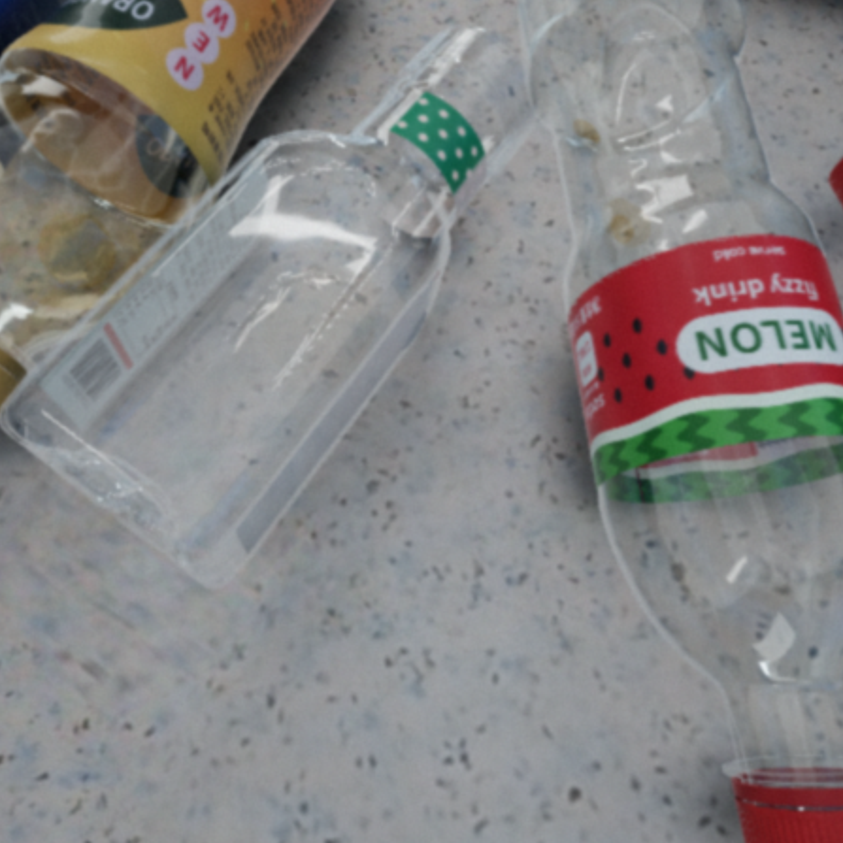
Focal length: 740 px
depth from camera for the clear plastic bottle at (323, 229)
Answer: 6.6 inches
Teleop here, how wide is the clear plastic bottle at (323, 229) so I can set the jaws?
Answer: 2.6 inches
